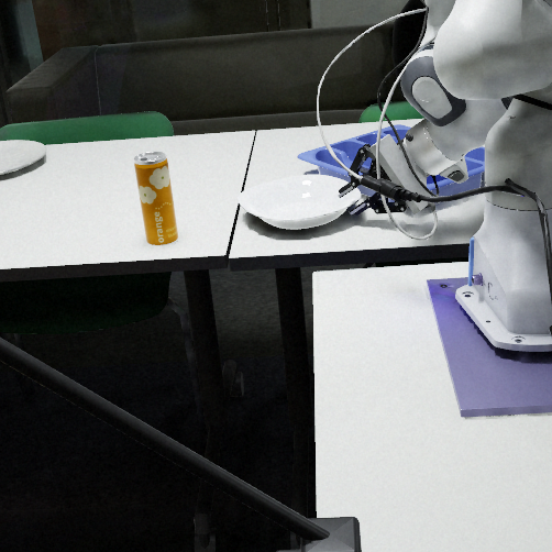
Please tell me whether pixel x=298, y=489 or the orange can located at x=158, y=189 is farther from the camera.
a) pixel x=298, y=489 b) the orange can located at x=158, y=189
a

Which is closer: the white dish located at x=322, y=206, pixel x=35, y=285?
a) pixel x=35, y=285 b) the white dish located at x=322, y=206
b

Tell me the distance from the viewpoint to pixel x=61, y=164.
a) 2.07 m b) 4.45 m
a

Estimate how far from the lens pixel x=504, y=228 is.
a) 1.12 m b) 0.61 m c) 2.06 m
a

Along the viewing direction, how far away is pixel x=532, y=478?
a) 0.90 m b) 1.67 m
a

